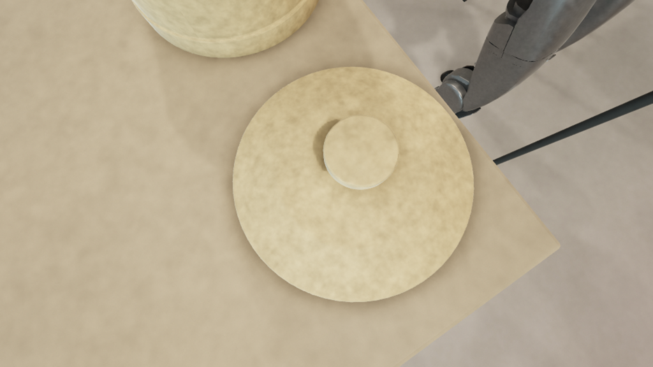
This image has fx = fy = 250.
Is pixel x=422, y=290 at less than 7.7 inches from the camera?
Yes
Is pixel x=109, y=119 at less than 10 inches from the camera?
Yes
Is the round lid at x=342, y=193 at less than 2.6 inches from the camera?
No
